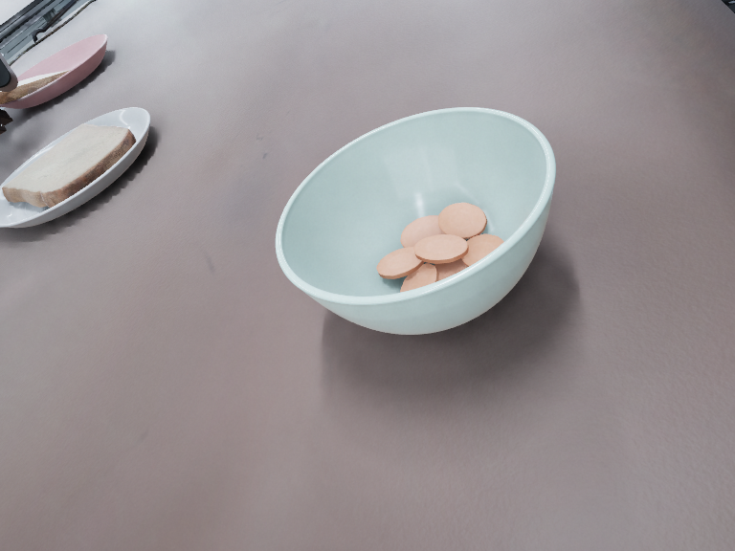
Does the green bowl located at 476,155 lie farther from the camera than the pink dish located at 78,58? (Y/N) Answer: N
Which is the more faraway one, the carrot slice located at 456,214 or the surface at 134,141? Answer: the surface at 134,141
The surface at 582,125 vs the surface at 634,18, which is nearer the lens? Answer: the surface at 582,125
